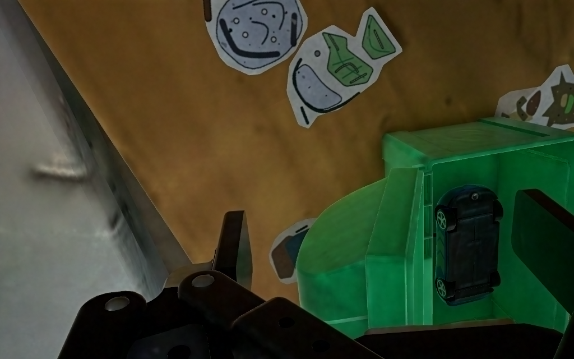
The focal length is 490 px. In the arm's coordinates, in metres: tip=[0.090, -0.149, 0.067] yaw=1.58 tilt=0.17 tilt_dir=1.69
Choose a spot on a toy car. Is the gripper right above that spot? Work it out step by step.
Toy car: at (464, 219)
Where the gripper would land: (310, 141)
Offset right in the image ~ 0.074 m
Offset up in the image ~ -0.045 m
Image right, in the arm's axes = (cos(yaw), sin(yaw)) = (cos(1.58), sin(1.58)) = (-0.009, 1.000)
Image up, in the arm's axes = (-sin(yaw), cos(yaw)) = (-1.000, -0.009)
Move = offset right * image right + offset up * image up = 0.074 * (-0.009, 1.000) + (-0.045) * (-1.000, -0.009) = (0.044, 0.074) m
Goal = tip + move = (0.090, -0.149) + (0.044, 0.074) = (0.134, -0.075) m
Distance to move = sqrt(0.044**2 + 0.074**2) = 0.086 m
Lined up (within 0.02 m)? 0.086 >= 0.02, so no
